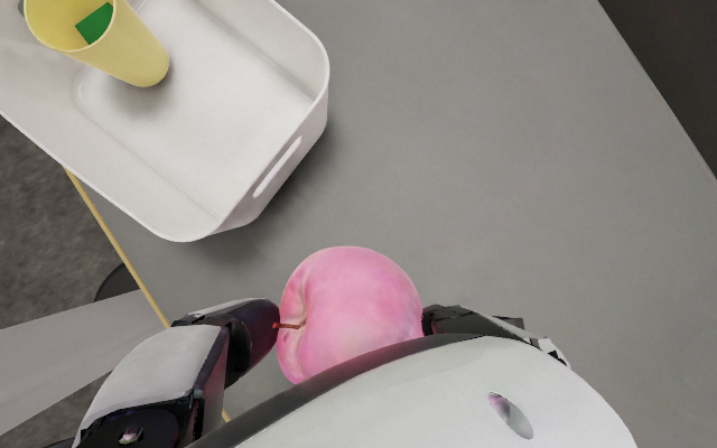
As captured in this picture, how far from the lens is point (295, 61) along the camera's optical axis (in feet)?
0.909

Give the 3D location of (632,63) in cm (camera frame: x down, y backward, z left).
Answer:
(-18.3, -31.5, -31.1)

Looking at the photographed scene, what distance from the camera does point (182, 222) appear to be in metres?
0.259

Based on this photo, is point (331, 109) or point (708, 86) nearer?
point (331, 109)

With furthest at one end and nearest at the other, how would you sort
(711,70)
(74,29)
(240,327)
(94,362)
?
(711,70) > (94,362) > (74,29) > (240,327)

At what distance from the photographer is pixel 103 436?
0.055 meters

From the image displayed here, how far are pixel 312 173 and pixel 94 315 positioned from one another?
2.215 feet

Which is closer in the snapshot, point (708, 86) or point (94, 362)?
point (94, 362)

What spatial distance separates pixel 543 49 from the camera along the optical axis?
1.036ft

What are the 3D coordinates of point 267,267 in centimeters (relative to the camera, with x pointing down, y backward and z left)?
(4.9, -31.7, 10.4)

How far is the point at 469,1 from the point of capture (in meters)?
0.316

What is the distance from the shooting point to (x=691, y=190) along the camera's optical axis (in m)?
0.314

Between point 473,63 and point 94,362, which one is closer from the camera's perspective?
point 473,63

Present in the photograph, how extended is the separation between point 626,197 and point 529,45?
0.205m

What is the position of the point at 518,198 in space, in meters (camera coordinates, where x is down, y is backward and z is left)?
(-0.029, -0.315, -0.182)

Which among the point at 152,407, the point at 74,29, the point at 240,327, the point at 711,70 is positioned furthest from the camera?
the point at 711,70

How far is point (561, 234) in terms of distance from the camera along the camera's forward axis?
31.5 cm

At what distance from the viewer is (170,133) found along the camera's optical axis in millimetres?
316

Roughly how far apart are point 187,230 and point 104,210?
0.506 feet

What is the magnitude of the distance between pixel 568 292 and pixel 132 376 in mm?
385

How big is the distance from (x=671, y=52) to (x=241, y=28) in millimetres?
1202

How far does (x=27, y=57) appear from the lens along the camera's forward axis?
272mm

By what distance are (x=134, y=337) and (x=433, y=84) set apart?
2.690 ft
